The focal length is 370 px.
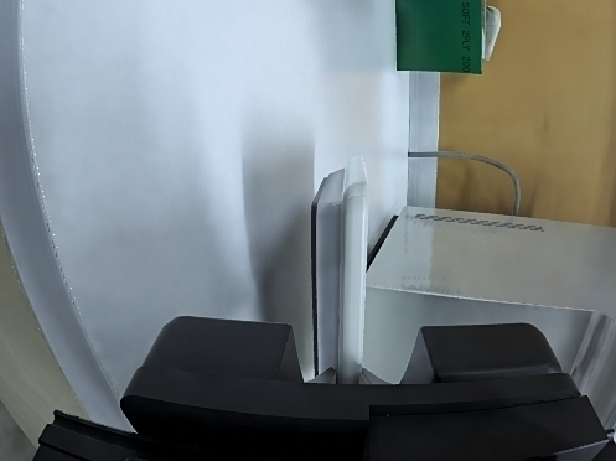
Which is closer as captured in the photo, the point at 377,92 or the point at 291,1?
the point at 291,1

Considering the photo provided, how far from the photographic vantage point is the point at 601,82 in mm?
450

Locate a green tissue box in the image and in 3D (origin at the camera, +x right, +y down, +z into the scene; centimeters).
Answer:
[419, 15], at (14.0, -28.6, 41.9)

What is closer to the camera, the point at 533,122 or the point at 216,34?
the point at 216,34

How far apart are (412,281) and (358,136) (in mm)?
146

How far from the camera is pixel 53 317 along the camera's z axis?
4.43 inches

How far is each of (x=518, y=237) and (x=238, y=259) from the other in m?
0.370

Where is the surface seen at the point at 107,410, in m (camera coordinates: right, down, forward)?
(-0.085, 0.073, 0.127)

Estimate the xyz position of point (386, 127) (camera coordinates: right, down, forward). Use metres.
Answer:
(0.095, -0.129, 0.442)

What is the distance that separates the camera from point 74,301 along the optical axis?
9.8 cm

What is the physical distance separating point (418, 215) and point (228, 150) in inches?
15.16

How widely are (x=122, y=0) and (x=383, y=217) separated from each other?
422 mm

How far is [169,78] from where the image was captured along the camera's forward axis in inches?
4.83

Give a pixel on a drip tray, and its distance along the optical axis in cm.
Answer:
(336,326), 14.1 cm

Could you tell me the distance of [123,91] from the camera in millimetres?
105

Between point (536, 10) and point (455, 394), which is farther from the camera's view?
point (536, 10)

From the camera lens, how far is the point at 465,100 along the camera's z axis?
570mm

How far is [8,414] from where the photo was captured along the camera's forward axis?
677mm

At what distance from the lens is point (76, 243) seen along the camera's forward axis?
0.319 feet
